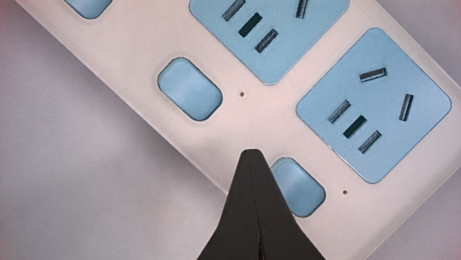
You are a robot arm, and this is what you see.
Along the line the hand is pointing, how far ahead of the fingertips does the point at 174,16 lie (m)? approximately 0.03 m
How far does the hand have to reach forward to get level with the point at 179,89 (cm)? approximately 2 cm
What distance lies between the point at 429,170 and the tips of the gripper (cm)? approximately 5 cm
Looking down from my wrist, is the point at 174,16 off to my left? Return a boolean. true
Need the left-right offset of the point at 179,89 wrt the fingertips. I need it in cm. left 2 cm
